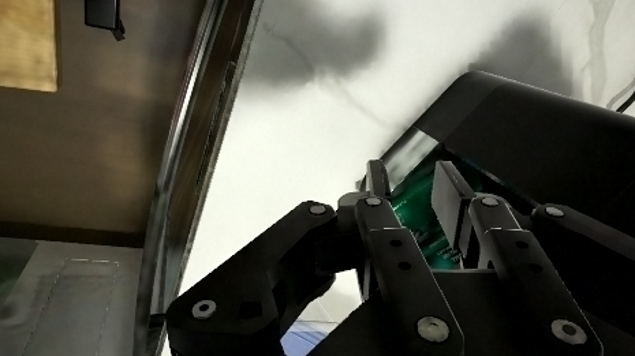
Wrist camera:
(1) what is distance of the surface at (x=243, y=239) to the camera
(Unit: inches)
Solution: roughly 12.8 inches
(2) Compute the depth difference, the surface at (x=160, y=21) minus the surface at (x=385, y=278). (Unit: inches)
Solution: roughly 37.7 inches
(3) Is it the surface at (x=291, y=281) or the surface at (x=66, y=270) that's closer to the camera?
Solution: the surface at (x=291, y=281)
(4) what is distance of the surface at (x=108, y=224) to the camera
(Unit: inches)
Solution: roughly 48.9 inches
